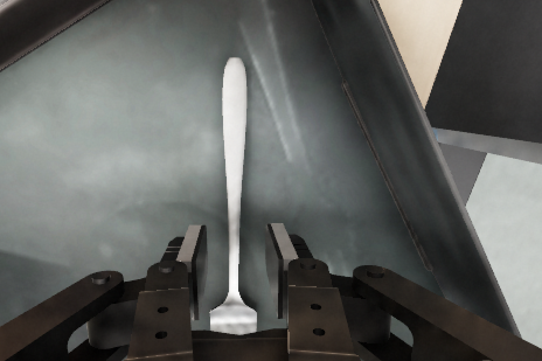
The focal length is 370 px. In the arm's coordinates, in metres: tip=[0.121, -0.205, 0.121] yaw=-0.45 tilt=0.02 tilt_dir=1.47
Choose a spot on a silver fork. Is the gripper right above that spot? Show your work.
Silver fork: at (236, 310)
Spot straight below the gripper: (236, 228)
Error right in the picture ≈ -0.001 m
Error up in the picture ≈ -0.045 m
Picture right, in the arm's axes = (cos(yaw), sin(yaw)) = (cos(-0.45), sin(-0.45)) = (0.900, -0.435)
Picture up, in the arm's axes = (-sin(yaw), cos(yaw)) = (0.435, 0.900)
Move = error right × picture right + error up × picture up = -0.001 × (0.900, -0.435) + (-0.045) × (0.435, 0.900) = (-0.020, -0.040) m
New position = tip + move = (0.121, -0.205) + (-0.020, -0.040) = (0.101, -0.245) m
Distance to move = √((-0.020)² + (-0.040)²) = 0.045 m
Lined up (within 0.02 m)? 0.045 ≥ 0.02, so no
